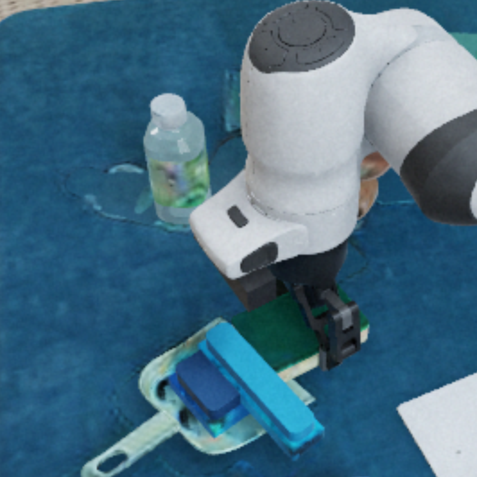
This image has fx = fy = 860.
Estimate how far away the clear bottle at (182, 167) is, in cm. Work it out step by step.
Actual size ≈ 5.9 cm
Edges: (149, 173), (207, 164)
Size in pixels = √((207 − 149)² + (173 − 164)²) = 59 px
Depth = focal length × actual size / size in pixels = 860 × 5.9 / 59 = 86.0 cm
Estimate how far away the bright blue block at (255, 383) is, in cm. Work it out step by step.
Actual size ≈ 13.8 cm
Edges: (208, 329), (311, 447)
Size in pixels = √((311 − 208)² + (447 − 329)²) = 157 px
Depth = focal length × actual size / size in pixels = 860 × 13.8 / 157 = 75.6 cm
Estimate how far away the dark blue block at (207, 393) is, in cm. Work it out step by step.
Actual size ≈ 7.2 cm
Edges: (181, 362), (233, 424)
Size in pixels = √((233 − 181)² + (424 − 362)²) = 81 px
Depth = focal length × actual size / size in pixels = 860 × 7.2 / 81 = 76.4 cm
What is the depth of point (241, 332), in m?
0.79
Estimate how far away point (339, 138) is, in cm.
58.2
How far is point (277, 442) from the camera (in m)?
0.73
